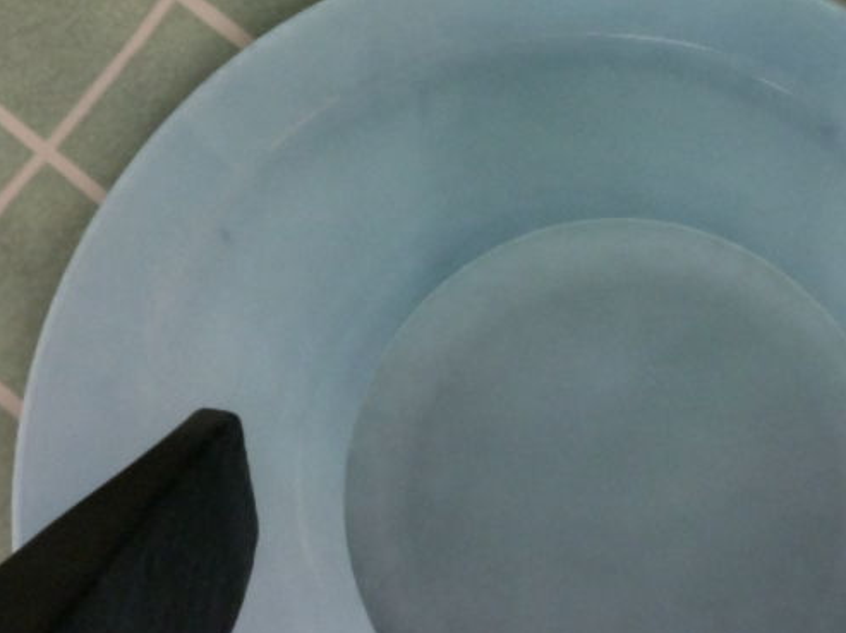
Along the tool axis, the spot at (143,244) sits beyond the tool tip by 2.1 inches.
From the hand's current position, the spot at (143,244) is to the left.
